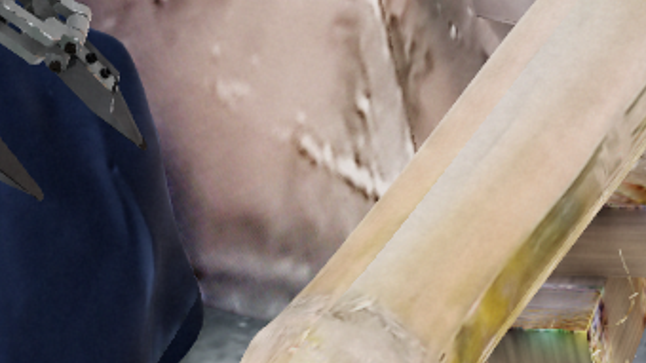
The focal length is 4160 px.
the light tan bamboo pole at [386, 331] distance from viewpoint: 1.70 m
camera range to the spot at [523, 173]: 1.77 m
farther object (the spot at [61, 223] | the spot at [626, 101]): the spot at [61, 223]
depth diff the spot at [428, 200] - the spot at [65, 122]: -0.62 m
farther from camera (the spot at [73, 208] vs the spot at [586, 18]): the spot at [73, 208]
